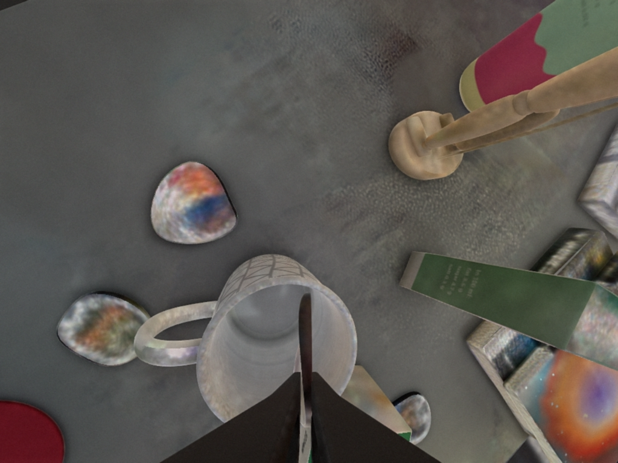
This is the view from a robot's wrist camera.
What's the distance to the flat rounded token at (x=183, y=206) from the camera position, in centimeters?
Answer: Approx. 17.0 cm.
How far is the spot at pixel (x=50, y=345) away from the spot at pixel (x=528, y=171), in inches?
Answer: Approx. 19.0 in.
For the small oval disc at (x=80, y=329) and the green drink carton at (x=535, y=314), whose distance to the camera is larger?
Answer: The small oval disc.
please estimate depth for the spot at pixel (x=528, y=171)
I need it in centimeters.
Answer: Approx. 27.1 cm.
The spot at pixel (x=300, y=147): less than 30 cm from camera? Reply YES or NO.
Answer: YES.
